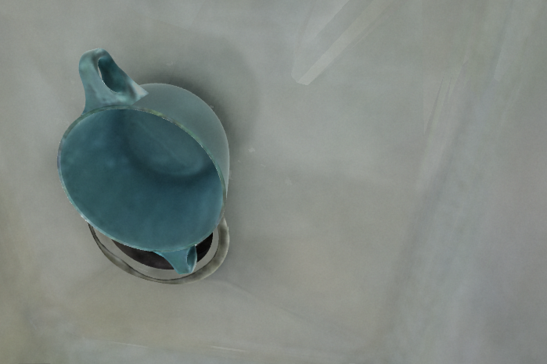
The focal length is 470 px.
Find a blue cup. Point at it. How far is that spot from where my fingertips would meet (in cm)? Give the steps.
Where the fingertips would meet: pixel (253, 347), depth ≈ 11.6 cm
Blue cup: pixel (178, 154), depth ≈ 32.2 cm
Ahead = object depth − fingertip depth = 32.2 − 11.6 = 20.6 cm
Right of the fingertips ≈ -5.1 cm
Down from the fingertips ≈ -8.6 cm
Straight-line distance = √(ahead² + right² + down²) = √(20.6² + (-5.1)² + (-8.6)²) = 22.9 cm
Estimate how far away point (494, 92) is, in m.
0.25
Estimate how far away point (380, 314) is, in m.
0.38
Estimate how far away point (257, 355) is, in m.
0.43
